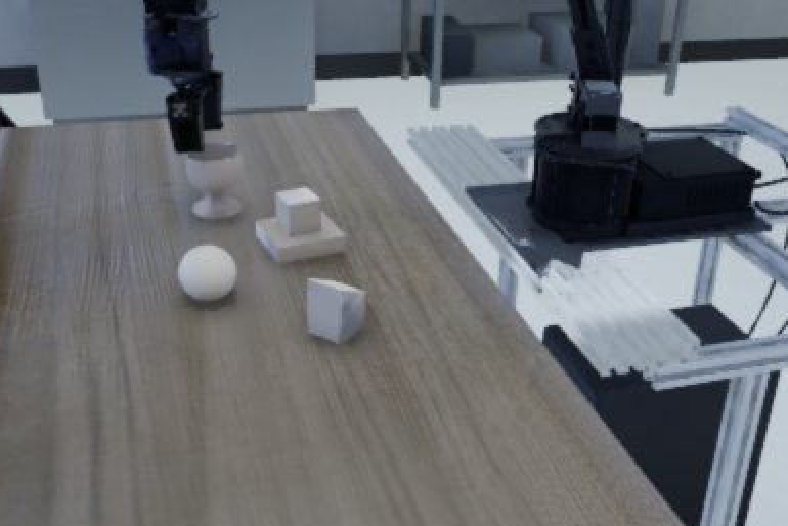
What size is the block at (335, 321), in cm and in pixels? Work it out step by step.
Actual span: about 4.5 cm
Edges: (335, 282), (335, 343)
Span in pixels = 343 - 282 = 61 px
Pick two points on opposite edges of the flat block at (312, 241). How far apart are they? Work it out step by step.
Actual span: about 6.5 cm
Edges: (268, 249), (345, 236)
Span in pixels = sqrt((345 - 268)^2 + (249 - 236)^2) = 78 px
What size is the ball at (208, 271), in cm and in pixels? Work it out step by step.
Actual span: about 4.0 cm
Edges: (188, 292), (227, 253)
Span in pixels = sqrt((227 - 188)^2 + (292 - 253)^2) = 55 px
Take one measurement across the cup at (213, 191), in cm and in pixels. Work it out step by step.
Actual span: about 7.1 cm
Edges: (213, 143), (213, 218)
Span in pixels = 218 - 143 = 75 px
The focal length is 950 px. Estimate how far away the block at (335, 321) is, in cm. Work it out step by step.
Distance from the camera = focal length * actual span / span in pixels = 950 * 4.5 / 61 = 70.1 cm
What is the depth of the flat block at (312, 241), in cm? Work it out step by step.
Distance from the camera = focal length * actual span / span in pixels = 950 * 6.5 / 78 = 79.2 cm
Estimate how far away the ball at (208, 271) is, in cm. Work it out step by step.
Distance from the camera = focal length * actual span / span in pixels = 950 * 4.0 / 55 = 69.1 cm
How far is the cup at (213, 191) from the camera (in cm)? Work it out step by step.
Distance from the camera = focal length * actual span / span in pixels = 950 * 7.1 / 75 = 89.9 cm
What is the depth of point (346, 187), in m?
0.935
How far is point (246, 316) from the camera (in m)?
0.702
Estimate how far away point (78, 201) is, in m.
0.875
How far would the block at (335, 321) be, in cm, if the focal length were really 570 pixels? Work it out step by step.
Distance from the camera = focal length * actual span / span in pixels = 570 * 4.5 / 61 = 42.0 cm
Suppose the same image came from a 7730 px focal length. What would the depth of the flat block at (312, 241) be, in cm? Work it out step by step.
Distance from the camera = focal length * actual span / span in pixels = 7730 * 6.5 / 78 = 644.2 cm
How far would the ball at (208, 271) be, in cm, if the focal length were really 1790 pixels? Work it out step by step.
Distance from the camera = focal length * actual span / span in pixels = 1790 * 4.0 / 55 = 130.2 cm
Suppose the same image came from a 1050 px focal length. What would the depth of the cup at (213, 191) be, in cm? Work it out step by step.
Distance from the camera = focal length * actual span / span in pixels = 1050 * 7.1 / 75 = 99.4 cm
